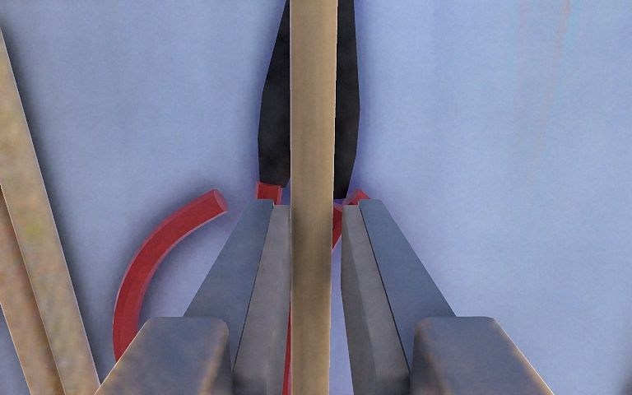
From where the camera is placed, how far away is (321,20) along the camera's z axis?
0.243 ft

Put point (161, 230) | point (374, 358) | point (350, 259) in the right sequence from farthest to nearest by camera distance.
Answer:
point (161, 230) > point (350, 259) > point (374, 358)

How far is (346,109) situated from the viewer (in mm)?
116

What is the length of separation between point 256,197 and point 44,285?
2.48 inches

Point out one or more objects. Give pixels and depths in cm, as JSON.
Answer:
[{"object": "tan stick", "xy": [15, 190], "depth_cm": 11.7}, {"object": "red handled scissors", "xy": [201, 211], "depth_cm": 12.1}]

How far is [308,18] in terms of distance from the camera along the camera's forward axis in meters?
0.07

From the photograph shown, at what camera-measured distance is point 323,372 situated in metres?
0.10

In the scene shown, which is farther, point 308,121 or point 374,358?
point 308,121

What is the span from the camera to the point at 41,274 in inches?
4.90

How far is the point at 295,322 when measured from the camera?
3.64 inches

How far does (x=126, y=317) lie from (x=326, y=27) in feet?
0.33

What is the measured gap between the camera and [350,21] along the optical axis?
0.11 m

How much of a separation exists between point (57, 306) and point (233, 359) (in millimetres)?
108

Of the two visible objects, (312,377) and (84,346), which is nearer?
(312,377)

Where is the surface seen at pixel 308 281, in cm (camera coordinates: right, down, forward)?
(-0.1, 1.6, 8.8)

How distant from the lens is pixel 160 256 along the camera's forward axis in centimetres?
12.5

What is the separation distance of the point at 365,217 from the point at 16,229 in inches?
3.82

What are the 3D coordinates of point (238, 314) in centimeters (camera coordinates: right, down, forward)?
(-0.8, 1.3, 4.9)
